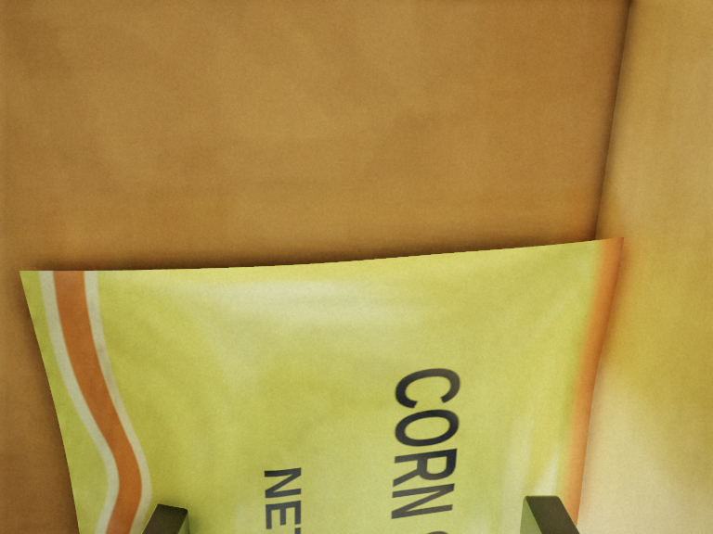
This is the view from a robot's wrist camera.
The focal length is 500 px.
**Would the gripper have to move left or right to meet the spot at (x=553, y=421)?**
right

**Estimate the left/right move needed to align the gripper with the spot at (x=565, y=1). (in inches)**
right 1.7 in

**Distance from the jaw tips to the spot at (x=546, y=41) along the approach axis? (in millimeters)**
18 mm

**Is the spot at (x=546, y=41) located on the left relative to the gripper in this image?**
nope

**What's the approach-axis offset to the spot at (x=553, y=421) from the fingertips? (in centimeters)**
1.0 cm

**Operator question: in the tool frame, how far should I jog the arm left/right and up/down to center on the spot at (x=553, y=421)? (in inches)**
right 1.8 in, up 0.6 in

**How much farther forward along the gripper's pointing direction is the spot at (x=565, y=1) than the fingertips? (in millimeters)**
19 mm

